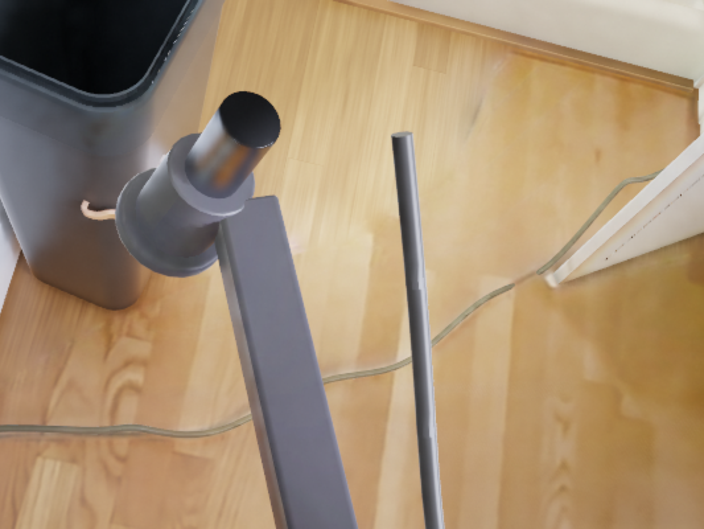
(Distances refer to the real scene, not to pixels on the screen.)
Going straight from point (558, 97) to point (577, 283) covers 33 cm.
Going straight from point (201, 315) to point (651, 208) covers 63 cm.
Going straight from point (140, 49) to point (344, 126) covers 45 cm.
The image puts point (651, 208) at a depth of 127 cm.
